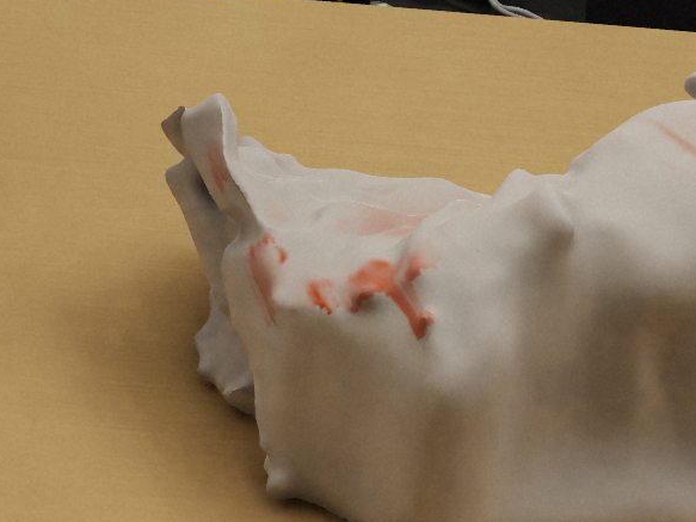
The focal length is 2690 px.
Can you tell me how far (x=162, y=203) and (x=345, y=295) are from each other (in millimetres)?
322

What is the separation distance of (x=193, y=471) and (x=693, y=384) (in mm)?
236

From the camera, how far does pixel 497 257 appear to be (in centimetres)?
117.1

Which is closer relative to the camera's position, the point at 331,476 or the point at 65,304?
the point at 331,476

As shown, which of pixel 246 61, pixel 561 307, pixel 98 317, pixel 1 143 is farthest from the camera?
pixel 246 61

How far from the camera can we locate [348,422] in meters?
1.198

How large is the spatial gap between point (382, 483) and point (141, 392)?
17.4 cm

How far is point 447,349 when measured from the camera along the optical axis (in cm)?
115.5

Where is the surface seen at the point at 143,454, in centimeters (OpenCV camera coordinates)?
(-9.6, 9.1, 126.6)

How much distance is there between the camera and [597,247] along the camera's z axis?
1.185 metres

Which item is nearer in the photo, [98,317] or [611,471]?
[611,471]

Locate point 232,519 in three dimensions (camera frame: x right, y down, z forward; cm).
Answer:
(-5.3, 11.7, 122.4)

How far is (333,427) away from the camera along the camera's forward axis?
47.43 inches

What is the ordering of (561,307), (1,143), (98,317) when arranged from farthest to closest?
(1,143), (98,317), (561,307)

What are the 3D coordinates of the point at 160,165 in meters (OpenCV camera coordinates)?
(-0.107, -0.054, 1.530)

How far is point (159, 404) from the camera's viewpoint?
1306 mm

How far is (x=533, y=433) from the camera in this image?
47.42 inches

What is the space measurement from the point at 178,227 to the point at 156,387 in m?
0.168

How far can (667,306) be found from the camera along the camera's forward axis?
3.898 ft

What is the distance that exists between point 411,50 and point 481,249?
535 mm

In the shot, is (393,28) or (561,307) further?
(393,28)

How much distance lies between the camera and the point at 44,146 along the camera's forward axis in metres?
1.541

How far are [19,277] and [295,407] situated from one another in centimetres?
24.8
